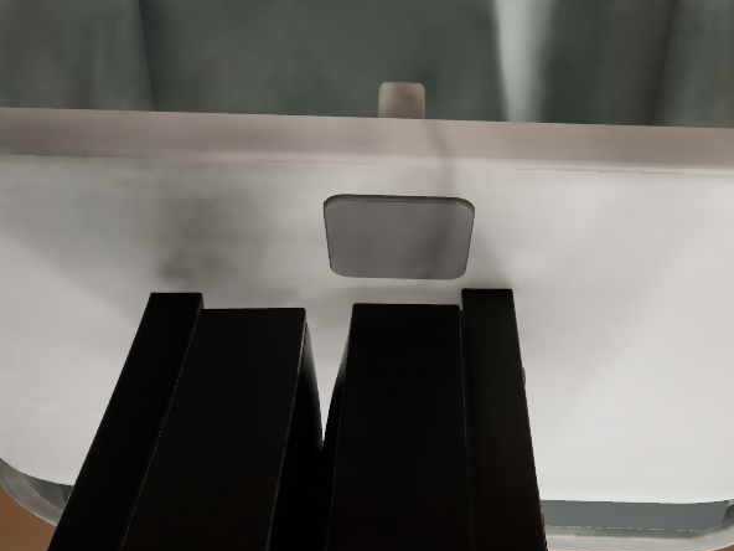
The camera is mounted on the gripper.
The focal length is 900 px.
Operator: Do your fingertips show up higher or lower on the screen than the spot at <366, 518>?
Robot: Higher.
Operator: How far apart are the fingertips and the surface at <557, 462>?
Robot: Around 6.2 centimeters.
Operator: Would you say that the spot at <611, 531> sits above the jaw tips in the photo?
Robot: No.
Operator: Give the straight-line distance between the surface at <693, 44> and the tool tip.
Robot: Around 15.9 centimeters.
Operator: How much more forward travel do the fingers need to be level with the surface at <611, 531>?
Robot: Around 4.4 centimeters.
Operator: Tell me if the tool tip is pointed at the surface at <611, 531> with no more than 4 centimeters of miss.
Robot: No.
